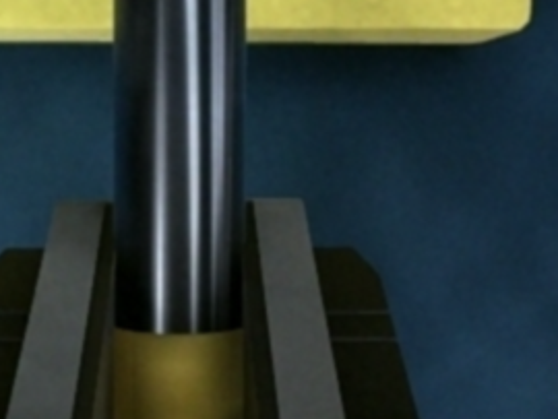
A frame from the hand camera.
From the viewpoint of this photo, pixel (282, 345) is 9.1cm away.
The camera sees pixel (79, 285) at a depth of 9.7cm.
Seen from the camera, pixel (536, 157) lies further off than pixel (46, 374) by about 9.5cm.
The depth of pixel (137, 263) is 9.9cm.
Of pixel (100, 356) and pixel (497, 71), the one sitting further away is pixel (497, 71).
